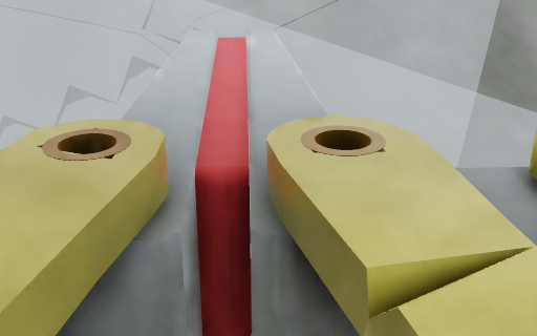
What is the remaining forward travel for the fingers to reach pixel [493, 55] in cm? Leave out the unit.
3.4
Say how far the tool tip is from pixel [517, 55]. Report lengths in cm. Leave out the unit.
7.2
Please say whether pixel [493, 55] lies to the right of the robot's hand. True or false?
true
